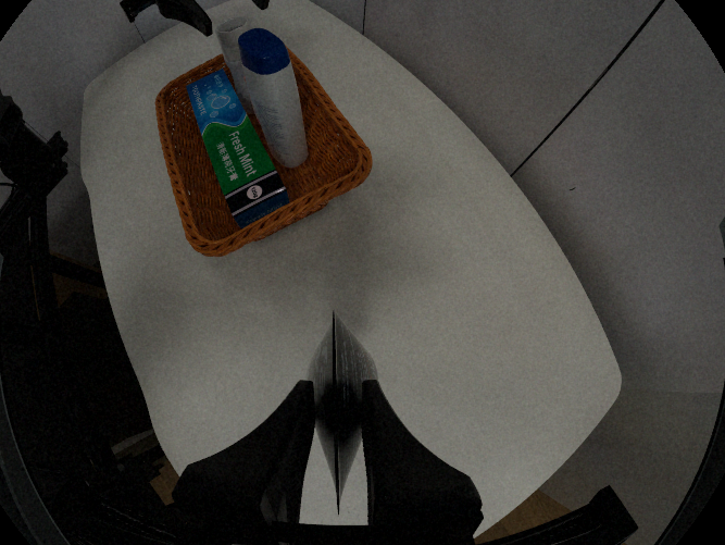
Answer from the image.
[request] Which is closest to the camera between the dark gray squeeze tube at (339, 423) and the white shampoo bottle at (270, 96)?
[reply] dark gray squeeze tube
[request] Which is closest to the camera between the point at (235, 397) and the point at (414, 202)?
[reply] point at (235, 397)
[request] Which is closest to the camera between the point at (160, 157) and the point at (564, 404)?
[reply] point at (564, 404)
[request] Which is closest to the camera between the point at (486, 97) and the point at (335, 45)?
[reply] point at (486, 97)
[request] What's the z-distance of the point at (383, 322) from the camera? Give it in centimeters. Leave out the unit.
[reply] 31.4
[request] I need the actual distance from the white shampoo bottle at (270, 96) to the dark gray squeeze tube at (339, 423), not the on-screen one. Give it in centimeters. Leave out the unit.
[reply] 25.0
